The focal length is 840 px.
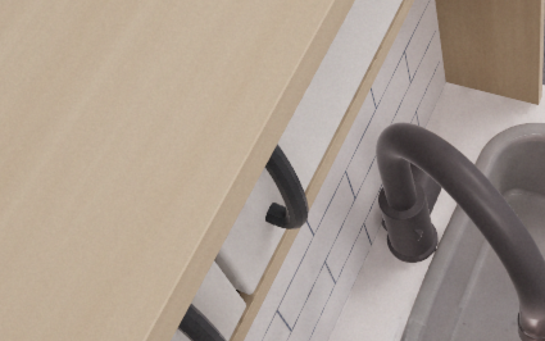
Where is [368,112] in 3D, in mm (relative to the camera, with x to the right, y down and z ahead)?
(62, -38, 537)

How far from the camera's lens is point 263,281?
1.001 ft

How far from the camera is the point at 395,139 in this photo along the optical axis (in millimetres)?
458

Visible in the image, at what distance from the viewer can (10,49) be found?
0.194 meters

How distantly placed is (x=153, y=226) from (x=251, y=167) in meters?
0.022

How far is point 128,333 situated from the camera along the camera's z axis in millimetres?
150

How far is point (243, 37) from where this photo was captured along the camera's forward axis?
0.584 feet

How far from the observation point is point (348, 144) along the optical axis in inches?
20.51

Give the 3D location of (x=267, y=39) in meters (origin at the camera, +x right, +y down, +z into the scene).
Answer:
(-0.001, -0.028, 0.176)

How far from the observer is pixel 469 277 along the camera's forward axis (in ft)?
2.149

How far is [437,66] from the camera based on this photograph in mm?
645

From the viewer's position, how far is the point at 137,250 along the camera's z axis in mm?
158

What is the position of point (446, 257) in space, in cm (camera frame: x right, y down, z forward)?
(12.4, 6.1, 59.8)
